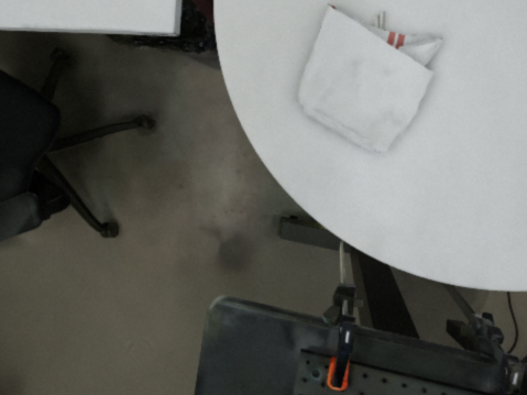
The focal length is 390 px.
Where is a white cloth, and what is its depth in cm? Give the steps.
Position in the image: (369, 62)
Opposite edges: (311, 51), (420, 100)
Size in pixels = √((420 - 311)² + (100 - 51)²) = 120 px
Actual size ≈ 17.7 cm
Distance = focal length × actual size / size in pixels = 390 × 17.7 / 120 = 57.5 cm
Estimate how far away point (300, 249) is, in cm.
139.2
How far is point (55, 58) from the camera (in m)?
1.409
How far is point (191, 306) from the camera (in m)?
1.447
